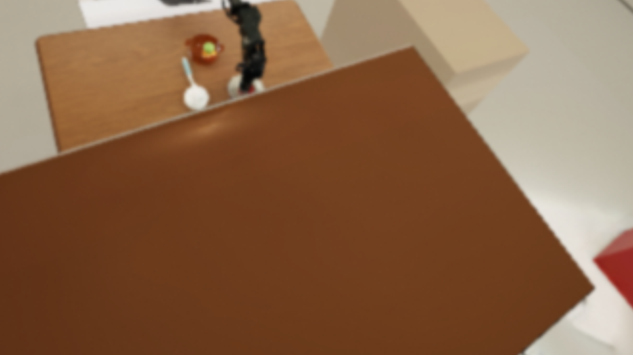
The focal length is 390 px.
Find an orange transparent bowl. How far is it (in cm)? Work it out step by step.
Pixel: (196, 47)
Endpoints: (187, 49), (224, 49)
Size in pixels = 224 - 187 = 37 px
Physical size ~ 10.6 cm
Depth = focal length * physical size / size in pixels = 390 * 10.6 / 37 = 111.7 cm
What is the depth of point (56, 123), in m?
0.891
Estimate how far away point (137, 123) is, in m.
0.937
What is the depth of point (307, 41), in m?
1.214
